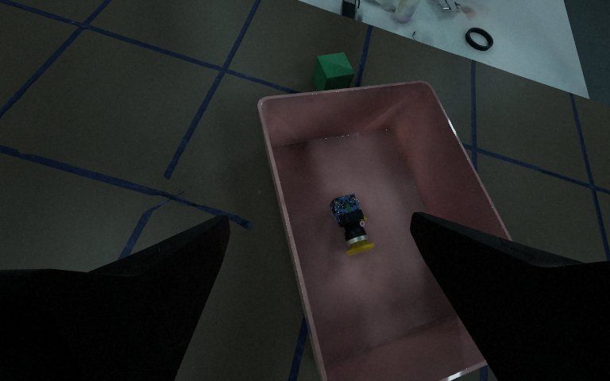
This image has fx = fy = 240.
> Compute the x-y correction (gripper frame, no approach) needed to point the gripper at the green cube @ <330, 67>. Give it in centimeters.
4.3 centimeters to the right, then 10.5 centimeters up.
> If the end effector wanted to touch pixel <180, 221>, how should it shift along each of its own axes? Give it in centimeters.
16.8 centimeters to the left, then 9.5 centimeters down, then 18.6 centimeters forward.
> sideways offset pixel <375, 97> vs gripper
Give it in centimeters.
9.7 centimeters to the right.
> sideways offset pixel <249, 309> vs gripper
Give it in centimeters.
7.2 centimeters to the left.
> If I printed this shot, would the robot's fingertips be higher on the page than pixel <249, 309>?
Yes.
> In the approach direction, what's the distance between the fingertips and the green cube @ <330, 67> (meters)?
0.326 meters.
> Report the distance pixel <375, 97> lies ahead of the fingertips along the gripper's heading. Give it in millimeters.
248 millimeters.
